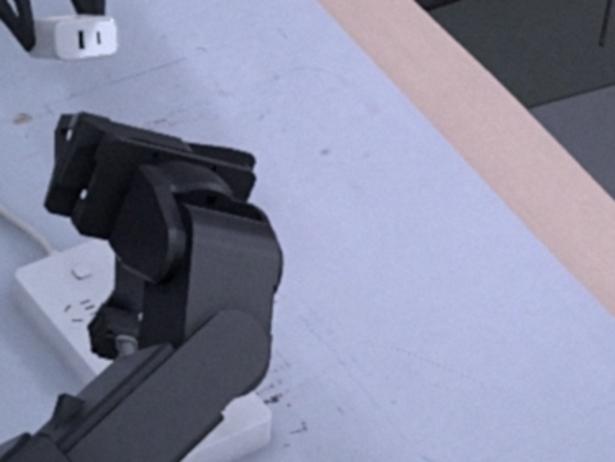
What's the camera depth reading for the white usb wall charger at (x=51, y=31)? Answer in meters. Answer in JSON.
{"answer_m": 1.87}

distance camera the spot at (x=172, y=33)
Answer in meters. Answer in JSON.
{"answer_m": 2.25}

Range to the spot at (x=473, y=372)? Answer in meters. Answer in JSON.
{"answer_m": 1.99}

